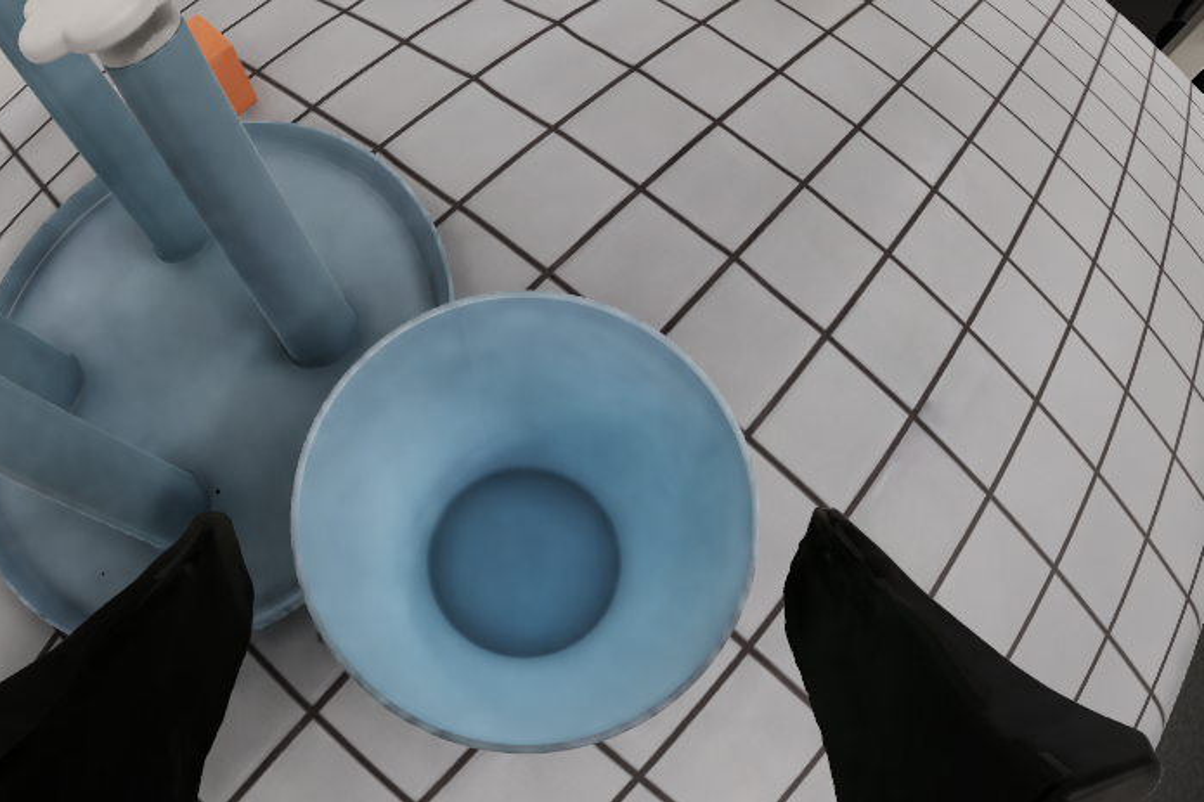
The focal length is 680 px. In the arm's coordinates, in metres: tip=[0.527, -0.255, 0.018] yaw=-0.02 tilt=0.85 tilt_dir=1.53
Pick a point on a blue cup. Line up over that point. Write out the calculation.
Blue cup: pixel (605, 517)
Going straight down, the gripper lands at: (525, 579)
Offset right in the picture ~ 0.022 m
Offset up in the picture ~ 0.017 m
Picture right, in the arm's axes = (cos(yaw), sin(yaw)) = (cos(-0.02), sin(-0.02)) = (1.000, -0.020)
Picture up, in the arm's axes = (-sin(yaw), cos(yaw)) = (0.020, 1.000)
Move = offset right * picture right + offset up * picture up = 0.022 * (1.000, -0.020) + 0.017 * (0.020, 1.000) = (0.022, 0.017) m
New position = tip + move = (0.527, -0.255) + (0.022, 0.017) = (0.549, -0.238) m
Length of the move = sqrt(0.022**2 + 0.017**2) = 0.028 m
Lined up to begin with (within 0.02 m)? 0.028 >= 0.02, so no
